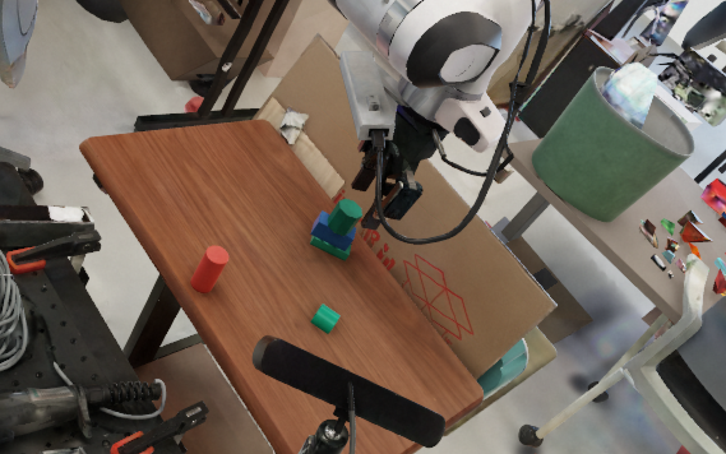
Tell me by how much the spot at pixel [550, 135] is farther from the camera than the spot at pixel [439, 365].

0.977 m

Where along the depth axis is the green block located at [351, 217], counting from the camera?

1.014 m

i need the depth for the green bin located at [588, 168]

1.908 m

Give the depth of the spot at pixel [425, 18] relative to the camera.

0.621 m

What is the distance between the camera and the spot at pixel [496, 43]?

0.667 m

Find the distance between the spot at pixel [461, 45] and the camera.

0.629 m

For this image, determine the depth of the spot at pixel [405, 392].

0.953 m

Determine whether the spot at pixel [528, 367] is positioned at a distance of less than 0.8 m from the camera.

no

